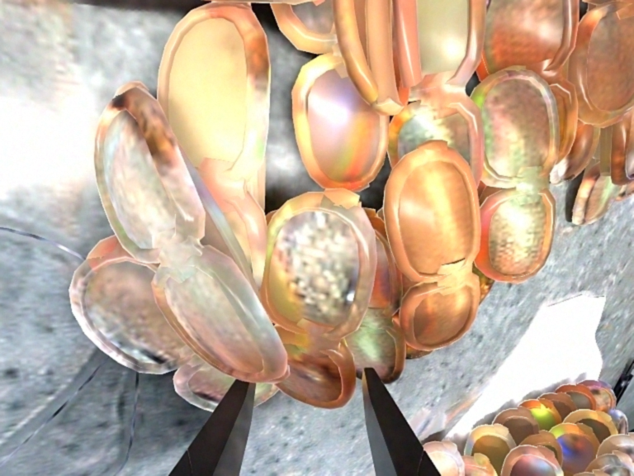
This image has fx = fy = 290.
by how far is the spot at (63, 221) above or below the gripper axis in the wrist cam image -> 65 mm up.
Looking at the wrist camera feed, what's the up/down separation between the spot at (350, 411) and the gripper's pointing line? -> 87 mm down.
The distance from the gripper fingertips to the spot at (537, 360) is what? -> Around 279 mm.
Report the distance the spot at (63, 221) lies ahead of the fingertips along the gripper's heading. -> Around 13 mm.
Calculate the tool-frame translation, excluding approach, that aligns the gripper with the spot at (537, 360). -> 220 mm right, 135 mm down.
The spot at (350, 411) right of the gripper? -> Yes.
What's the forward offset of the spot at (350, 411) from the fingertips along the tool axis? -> Around 32 mm.
